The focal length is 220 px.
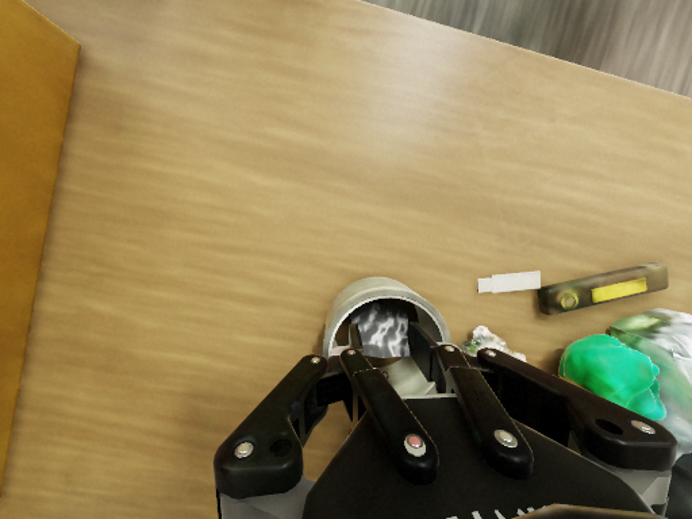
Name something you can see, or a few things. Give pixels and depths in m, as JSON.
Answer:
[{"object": "grey tape roll", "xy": [357, 295], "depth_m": 0.148}, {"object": "memory stick", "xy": [531, 283], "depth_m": 0.195}]

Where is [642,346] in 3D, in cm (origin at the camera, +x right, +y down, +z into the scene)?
(24.1, 7.1, 18.2)

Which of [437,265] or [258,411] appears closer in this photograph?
[258,411]

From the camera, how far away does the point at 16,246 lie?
0.532ft

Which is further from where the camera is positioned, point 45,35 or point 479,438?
point 45,35

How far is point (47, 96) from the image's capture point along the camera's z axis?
156 millimetres

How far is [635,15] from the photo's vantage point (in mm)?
847

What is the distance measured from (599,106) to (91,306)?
17.90 inches

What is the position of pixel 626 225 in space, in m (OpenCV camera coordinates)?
(0.247, -0.030, 0.197)

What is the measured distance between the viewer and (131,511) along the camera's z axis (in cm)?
20.5

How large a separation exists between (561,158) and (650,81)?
4.470 feet

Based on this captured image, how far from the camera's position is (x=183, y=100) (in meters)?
0.173

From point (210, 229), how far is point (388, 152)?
0.524ft

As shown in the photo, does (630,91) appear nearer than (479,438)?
No

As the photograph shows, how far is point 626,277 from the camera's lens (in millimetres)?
190

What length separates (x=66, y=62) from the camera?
161 mm

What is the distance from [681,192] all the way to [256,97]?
372 millimetres

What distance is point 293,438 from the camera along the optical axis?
0.221 ft
